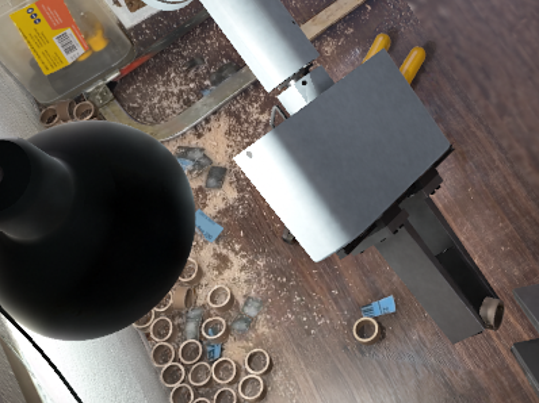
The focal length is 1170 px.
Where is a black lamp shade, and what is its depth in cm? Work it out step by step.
Location: (114, 235)
Edge pixels: (62, 124), (106, 335)
Size in pixels = sqrt((106 - 62)^2 + (335 - 124)^2) = 216 px
Real size ≈ 11.8 cm
Distance = focal length * real size / size in pixels = 1170 * 11.8 / 216 = 63.9 cm
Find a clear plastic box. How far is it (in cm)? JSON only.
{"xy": [15, 23], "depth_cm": 99.3}
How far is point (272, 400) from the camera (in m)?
0.931
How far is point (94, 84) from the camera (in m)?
1.084
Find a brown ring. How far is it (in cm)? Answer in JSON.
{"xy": [489, 309], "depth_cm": 76.1}
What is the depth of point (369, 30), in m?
1.074
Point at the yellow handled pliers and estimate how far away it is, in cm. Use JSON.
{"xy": [415, 60], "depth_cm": 102.6}
